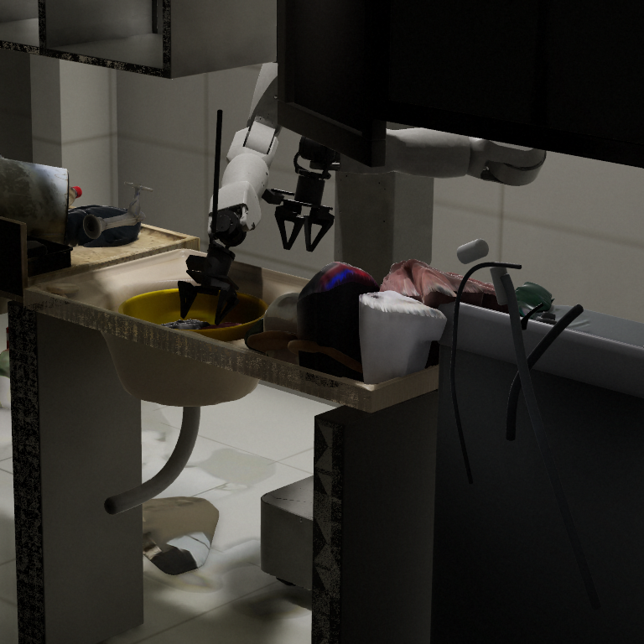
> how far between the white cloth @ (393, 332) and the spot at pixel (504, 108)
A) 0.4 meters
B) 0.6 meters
B)
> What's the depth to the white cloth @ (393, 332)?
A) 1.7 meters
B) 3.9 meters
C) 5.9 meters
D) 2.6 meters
B)
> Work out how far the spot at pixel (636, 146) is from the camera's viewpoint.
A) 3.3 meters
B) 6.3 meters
A)
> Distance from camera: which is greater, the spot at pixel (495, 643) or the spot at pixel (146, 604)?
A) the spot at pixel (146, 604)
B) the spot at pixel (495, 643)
A)
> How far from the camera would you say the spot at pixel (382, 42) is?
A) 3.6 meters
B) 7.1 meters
A)
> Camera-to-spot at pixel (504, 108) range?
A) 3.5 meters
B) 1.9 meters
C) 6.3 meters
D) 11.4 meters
A)
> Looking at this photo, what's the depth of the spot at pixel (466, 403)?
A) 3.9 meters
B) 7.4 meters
A)
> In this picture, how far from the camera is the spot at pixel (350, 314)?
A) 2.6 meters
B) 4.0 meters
B)
